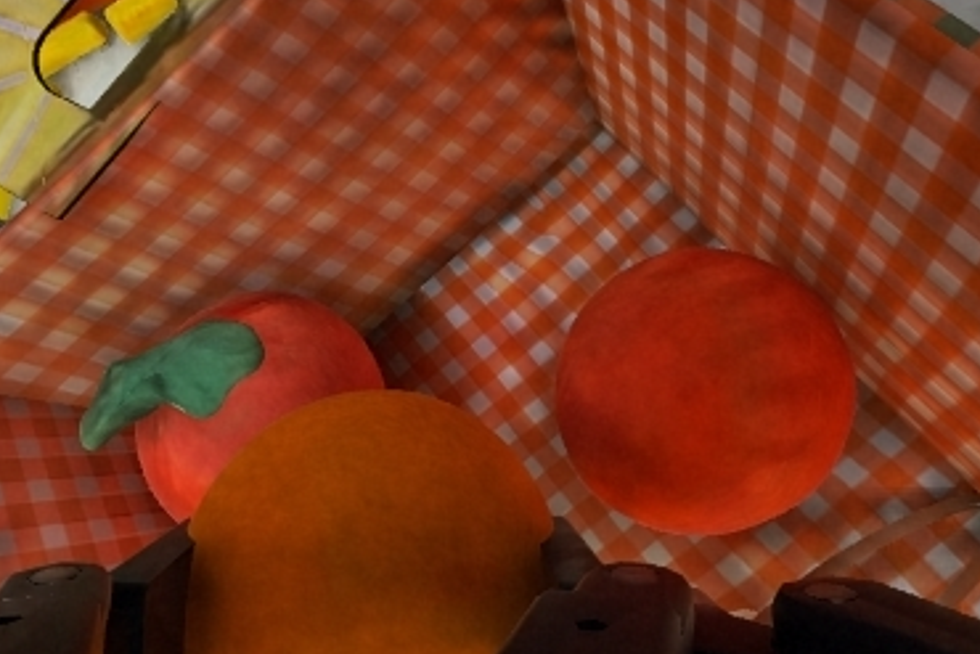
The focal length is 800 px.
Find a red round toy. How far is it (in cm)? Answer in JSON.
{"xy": [756, 401], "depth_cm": 13.3}
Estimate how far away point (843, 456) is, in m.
0.163
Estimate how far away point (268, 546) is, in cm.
10.6
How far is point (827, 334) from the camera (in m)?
0.140
